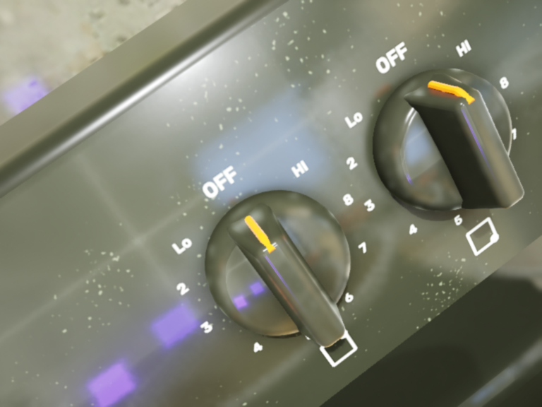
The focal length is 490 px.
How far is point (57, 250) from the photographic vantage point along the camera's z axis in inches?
6.21

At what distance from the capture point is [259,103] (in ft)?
0.54

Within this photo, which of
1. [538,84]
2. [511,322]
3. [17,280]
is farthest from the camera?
[511,322]

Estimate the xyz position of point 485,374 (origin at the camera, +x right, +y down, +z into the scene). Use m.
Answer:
(0.130, 0.103, 0.299)

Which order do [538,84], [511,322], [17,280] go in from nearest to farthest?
[17,280] < [538,84] < [511,322]

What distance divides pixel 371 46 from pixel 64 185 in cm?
11.1

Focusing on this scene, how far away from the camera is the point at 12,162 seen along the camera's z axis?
0.508 feet

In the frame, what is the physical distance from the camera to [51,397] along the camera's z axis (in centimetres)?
16.7

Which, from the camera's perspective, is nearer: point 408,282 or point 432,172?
point 432,172

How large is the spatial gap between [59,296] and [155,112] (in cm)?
6.7

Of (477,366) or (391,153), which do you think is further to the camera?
(477,366)

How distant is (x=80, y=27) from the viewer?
23.8 cm

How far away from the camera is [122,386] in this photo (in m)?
0.17

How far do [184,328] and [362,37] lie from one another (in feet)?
0.39

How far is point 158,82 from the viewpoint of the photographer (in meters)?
0.16

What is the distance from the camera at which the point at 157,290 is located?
6.60 inches

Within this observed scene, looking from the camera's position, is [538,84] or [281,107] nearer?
[281,107]

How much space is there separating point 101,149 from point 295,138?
0.06 m

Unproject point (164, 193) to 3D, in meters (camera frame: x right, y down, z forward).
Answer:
(-0.035, -0.003, 0.162)

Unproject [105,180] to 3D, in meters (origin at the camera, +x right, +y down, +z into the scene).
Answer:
(-0.053, -0.007, 0.157)

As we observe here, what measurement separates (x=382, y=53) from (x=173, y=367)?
0.432 feet

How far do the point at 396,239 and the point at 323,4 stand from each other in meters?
0.09

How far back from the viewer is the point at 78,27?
238 mm
